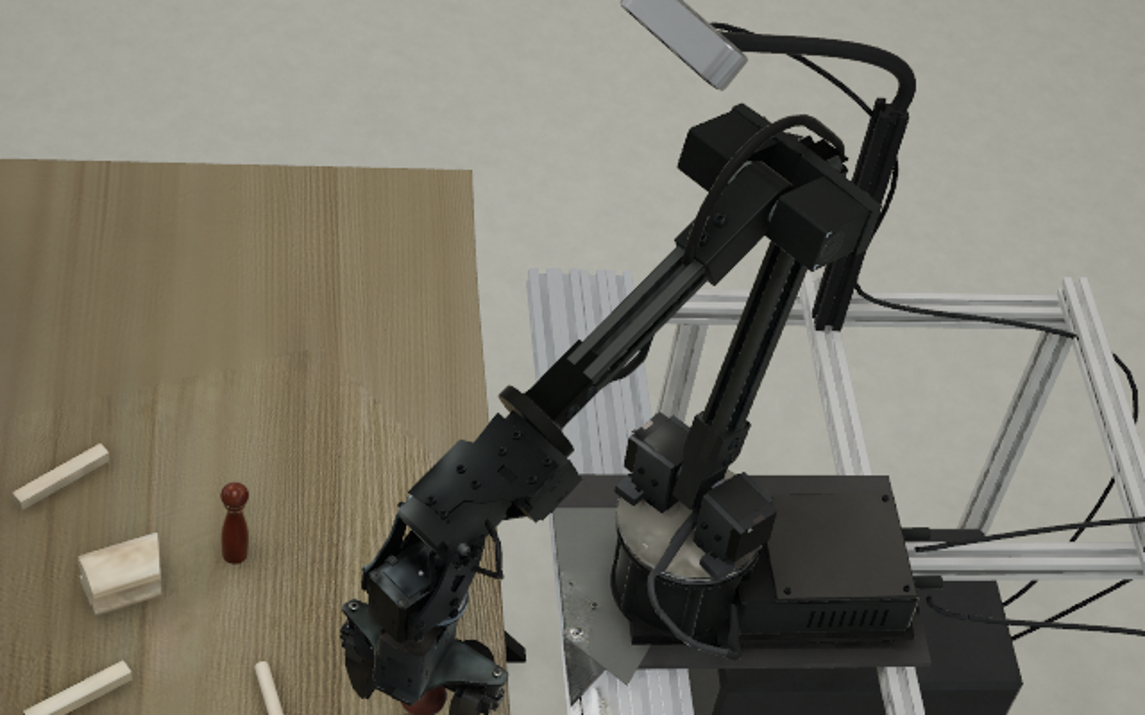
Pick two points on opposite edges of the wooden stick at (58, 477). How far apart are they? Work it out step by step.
True size ≈ 7.1 cm
Edges: (14, 503), (107, 450)
Size in pixels = √((107 - 14)² + (503 - 450)²) = 107 px
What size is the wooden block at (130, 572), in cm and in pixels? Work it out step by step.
True size ≈ 5.4 cm
Edges: (82, 587), (159, 564)
Size in pixels = √((159 - 82)² + (587 - 564)²) = 80 px
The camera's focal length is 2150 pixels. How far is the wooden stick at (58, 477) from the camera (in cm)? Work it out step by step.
Distance from the camera = focal length × true size / size in pixels = 2150 × 7.1 / 107 = 142.7 cm
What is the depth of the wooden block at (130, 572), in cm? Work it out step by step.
Distance from the camera = focal length × true size / size in pixels = 2150 × 5.4 / 80 = 145.1 cm
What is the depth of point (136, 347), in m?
1.527
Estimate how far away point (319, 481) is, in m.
1.469
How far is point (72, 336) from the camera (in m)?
1.527
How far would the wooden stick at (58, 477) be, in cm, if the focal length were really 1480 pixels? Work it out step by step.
Distance from the camera = focal length × true size / size in pixels = 1480 × 7.1 / 107 = 98.2 cm
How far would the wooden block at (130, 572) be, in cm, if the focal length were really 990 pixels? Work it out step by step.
Distance from the camera = focal length × true size / size in pixels = 990 × 5.4 / 80 = 66.8 cm
